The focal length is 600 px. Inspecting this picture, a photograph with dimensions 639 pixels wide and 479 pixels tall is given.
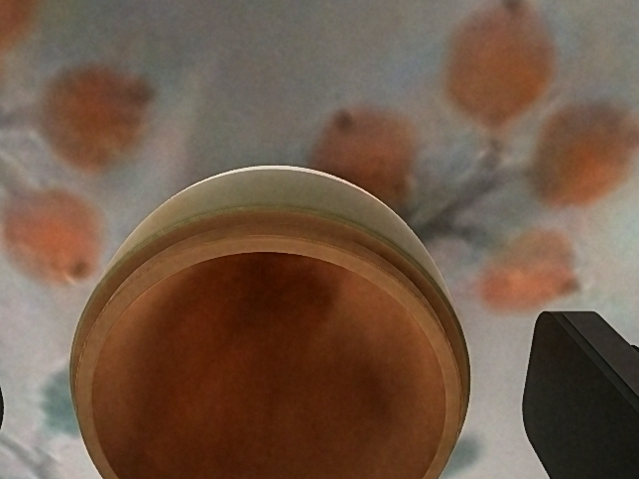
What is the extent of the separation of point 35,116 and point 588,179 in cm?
11.4

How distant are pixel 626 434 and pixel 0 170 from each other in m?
0.121

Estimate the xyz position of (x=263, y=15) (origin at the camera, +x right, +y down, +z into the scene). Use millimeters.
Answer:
(-11, -42, 115)

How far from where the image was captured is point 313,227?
0.244 feet

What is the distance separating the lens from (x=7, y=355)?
137 millimetres

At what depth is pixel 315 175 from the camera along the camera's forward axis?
0.291 ft

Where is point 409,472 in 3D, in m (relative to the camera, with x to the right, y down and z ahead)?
(0.013, 0.034, 0.086)

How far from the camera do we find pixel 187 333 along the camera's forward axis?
10.7cm

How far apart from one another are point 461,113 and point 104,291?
0.079m

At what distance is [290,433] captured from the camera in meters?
0.106

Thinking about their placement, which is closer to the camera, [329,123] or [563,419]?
[563,419]

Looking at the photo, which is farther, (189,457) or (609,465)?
(189,457)

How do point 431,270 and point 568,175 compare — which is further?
point 568,175

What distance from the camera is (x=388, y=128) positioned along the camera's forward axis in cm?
12.3

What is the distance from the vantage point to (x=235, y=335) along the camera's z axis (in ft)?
0.390

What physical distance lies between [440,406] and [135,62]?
3.36 inches

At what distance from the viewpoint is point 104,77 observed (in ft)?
0.386

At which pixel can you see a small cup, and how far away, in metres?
(308,336), 0.121 metres
